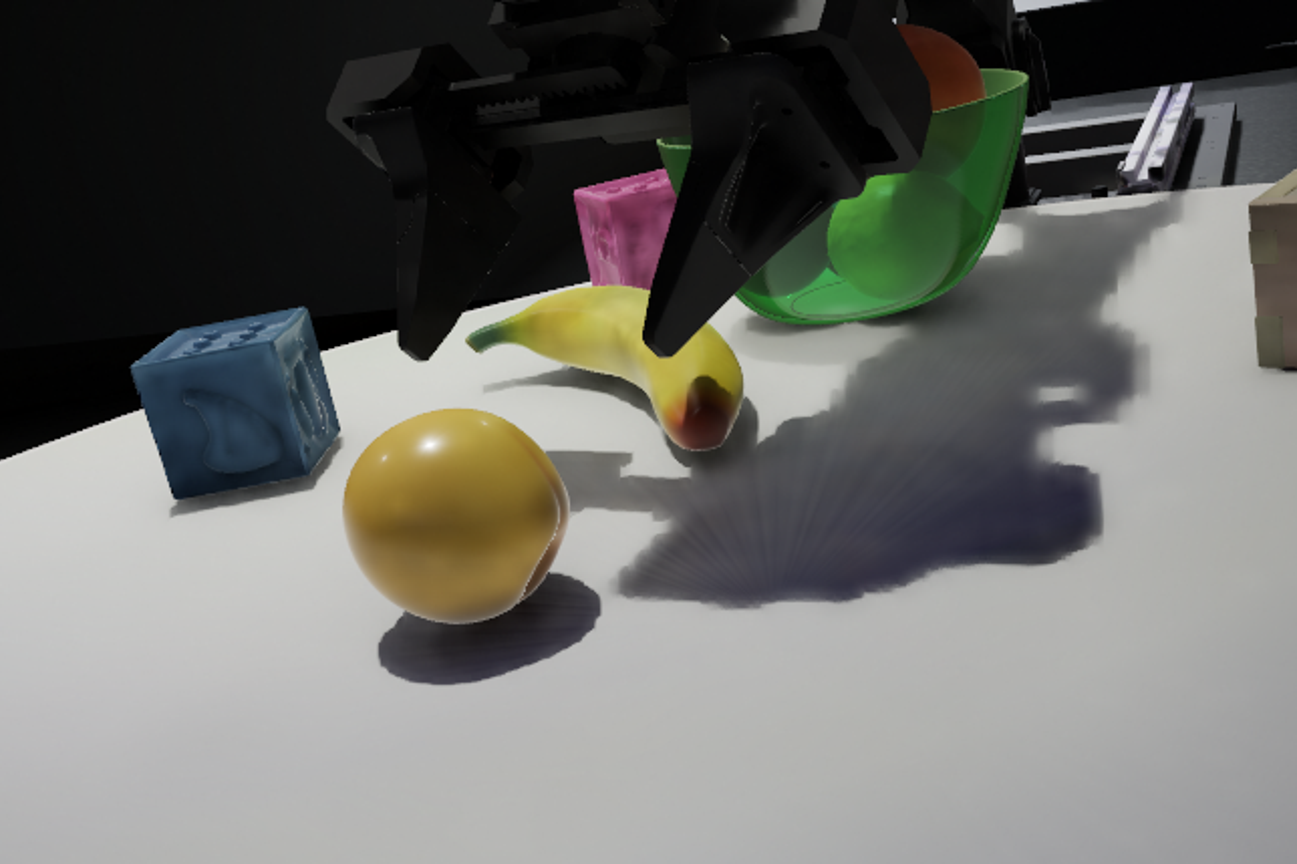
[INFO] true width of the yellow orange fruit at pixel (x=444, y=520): 5.7 cm.
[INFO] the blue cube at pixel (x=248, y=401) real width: 7.5 cm.
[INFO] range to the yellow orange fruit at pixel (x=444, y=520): 36.0 cm.
